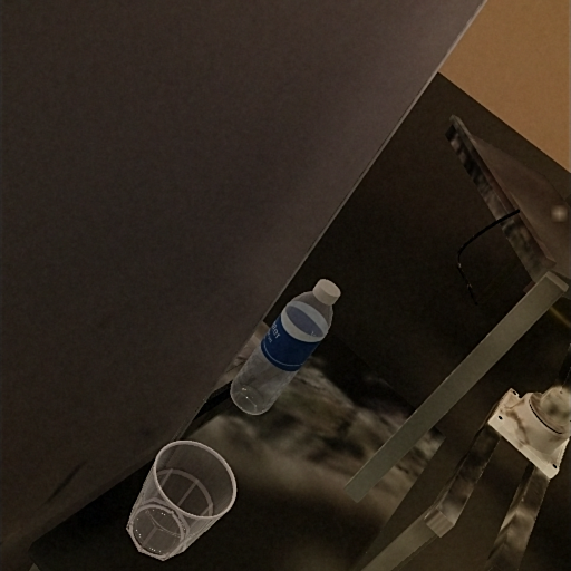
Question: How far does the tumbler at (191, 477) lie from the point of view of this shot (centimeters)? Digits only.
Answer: 68.0

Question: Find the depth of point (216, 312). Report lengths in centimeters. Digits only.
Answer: 58.7

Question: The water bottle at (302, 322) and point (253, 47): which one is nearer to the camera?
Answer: point (253, 47)

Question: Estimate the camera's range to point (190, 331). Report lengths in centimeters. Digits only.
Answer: 57.0

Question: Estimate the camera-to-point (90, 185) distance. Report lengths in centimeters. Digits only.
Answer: 31.5

